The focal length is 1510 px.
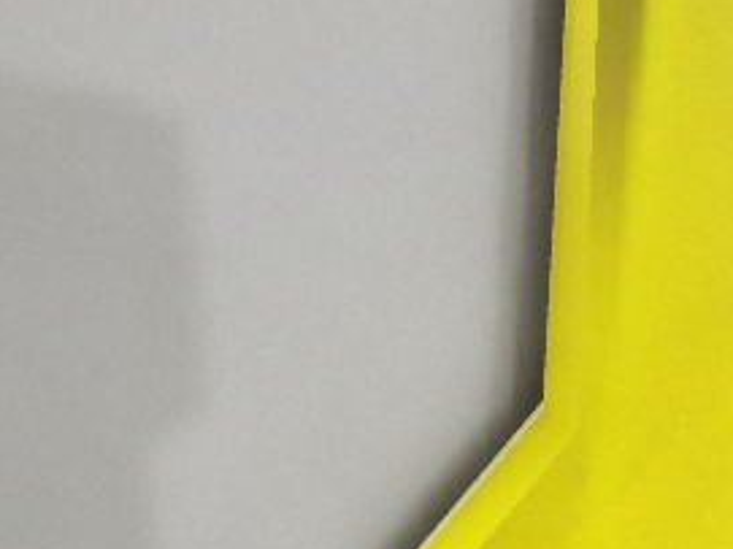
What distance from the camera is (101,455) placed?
132 mm

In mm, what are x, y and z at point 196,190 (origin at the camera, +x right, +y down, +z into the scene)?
(-14, -7, 128)

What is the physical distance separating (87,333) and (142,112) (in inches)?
0.76

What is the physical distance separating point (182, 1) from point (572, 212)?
0.037 m

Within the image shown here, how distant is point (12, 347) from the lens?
0.432 ft

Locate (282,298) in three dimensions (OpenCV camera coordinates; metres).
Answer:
(-0.007, 0.002, 0.129)

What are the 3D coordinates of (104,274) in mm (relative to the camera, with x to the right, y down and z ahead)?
(-22, 0, 130)

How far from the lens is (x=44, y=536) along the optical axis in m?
0.134

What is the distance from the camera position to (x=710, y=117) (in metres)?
0.112

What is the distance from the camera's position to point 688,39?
0.367ft

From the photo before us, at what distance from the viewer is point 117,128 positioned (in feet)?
0.421

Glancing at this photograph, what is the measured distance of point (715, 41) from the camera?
4.39 inches

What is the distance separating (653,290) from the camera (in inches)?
4.51

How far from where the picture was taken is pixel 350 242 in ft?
0.418
